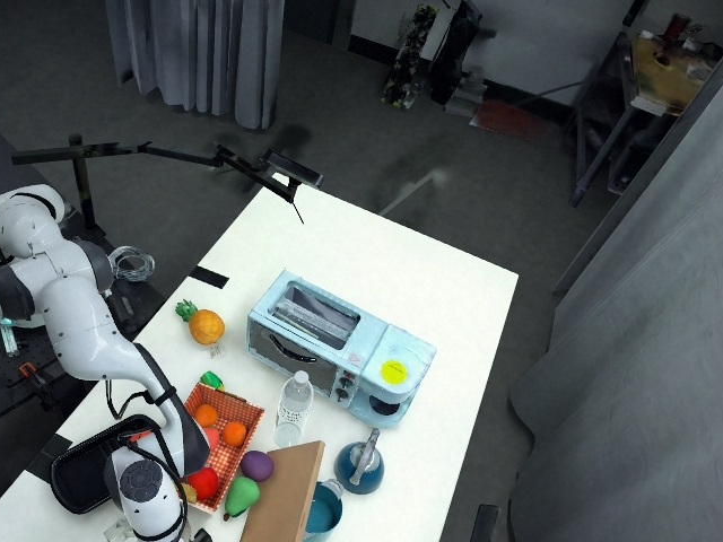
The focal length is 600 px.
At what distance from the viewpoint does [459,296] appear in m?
1.915

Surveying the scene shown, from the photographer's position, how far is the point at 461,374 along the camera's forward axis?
1721 millimetres

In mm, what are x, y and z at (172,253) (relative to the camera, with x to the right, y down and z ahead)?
(-890, -82, 2767)

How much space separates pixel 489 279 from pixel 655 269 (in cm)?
48.7

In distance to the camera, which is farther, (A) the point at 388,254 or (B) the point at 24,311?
(A) the point at 388,254

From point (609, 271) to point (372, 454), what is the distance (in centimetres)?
142.5

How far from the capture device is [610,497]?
1.652 m

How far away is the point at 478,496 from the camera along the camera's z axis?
2.307 m

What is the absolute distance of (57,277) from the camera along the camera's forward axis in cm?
106.5

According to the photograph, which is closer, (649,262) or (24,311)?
(24,311)

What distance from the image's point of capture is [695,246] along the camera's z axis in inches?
67.39

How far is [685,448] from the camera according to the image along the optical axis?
1417 millimetres

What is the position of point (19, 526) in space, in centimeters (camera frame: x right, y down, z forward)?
(-72.6, 54.3, 123.4)

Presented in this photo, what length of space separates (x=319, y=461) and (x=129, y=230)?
1.894 meters

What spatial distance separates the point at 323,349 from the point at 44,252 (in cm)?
64.9

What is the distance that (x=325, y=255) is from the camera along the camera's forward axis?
1.913 meters

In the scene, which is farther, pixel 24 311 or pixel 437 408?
pixel 437 408

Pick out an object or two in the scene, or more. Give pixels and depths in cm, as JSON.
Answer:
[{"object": "clear water bottle", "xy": [288, 408], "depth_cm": 131.0}, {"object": "blue kettle", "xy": [374, 478], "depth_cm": 140.8}, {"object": "green toy pear", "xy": [240, 492], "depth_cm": 131.9}, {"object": "light blue toaster oven", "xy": [379, 387], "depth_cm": 141.7}, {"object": "purple toy fruit", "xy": [259, 461], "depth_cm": 135.8}, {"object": "orange toy pineapple", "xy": [207, 321], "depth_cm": 156.4}]
